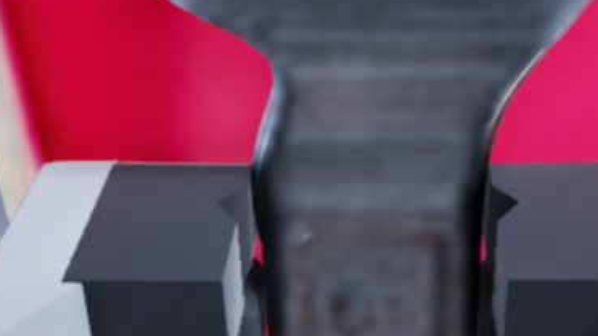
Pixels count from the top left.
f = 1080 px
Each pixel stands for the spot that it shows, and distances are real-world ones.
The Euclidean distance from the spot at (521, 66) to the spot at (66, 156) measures 5.9 cm.
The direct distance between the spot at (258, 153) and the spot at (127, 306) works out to 1.5 cm.
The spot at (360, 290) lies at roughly 7.9 cm from the camera.
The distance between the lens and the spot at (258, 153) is 7.4 cm.
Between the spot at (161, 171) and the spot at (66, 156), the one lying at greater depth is the spot at (66, 156).
